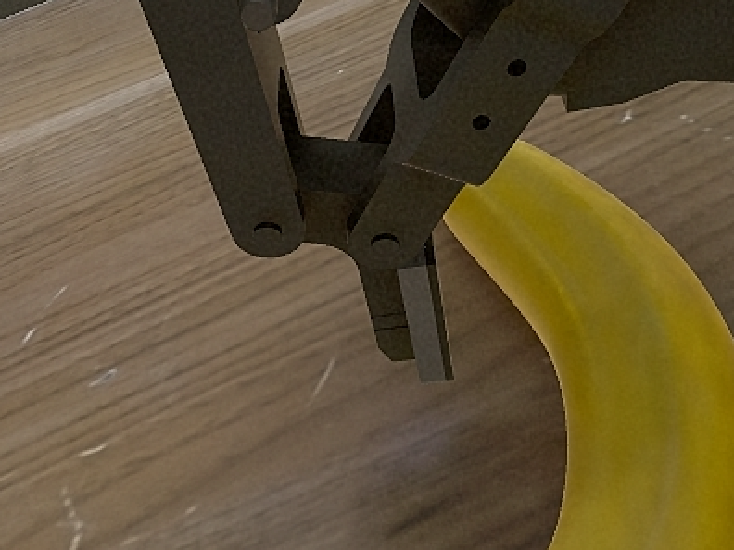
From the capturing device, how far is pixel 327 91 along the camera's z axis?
12.11 inches

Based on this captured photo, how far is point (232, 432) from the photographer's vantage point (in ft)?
0.698

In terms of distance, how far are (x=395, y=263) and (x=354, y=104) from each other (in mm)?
168

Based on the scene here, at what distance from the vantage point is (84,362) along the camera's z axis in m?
0.238

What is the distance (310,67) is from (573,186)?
0.150m

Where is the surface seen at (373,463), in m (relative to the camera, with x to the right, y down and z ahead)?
(0.001, 0.045, 0.200)

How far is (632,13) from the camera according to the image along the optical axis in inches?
4.36

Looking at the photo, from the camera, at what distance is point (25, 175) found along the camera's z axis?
308 mm

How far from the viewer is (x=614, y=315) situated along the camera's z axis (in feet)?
0.574

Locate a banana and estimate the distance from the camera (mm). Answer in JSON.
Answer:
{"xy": [688, 512], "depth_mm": 147}

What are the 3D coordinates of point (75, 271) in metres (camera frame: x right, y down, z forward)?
(-0.095, -0.001, 0.266)

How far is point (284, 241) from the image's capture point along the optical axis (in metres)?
0.136

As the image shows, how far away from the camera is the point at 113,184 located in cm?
29.3

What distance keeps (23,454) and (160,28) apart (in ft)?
0.502

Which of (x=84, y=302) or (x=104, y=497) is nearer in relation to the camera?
(x=104, y=497)

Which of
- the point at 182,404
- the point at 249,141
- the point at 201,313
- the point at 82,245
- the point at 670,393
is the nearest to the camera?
the point at 249,141

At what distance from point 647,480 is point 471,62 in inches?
3.31

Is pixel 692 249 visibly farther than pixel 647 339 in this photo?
Yes
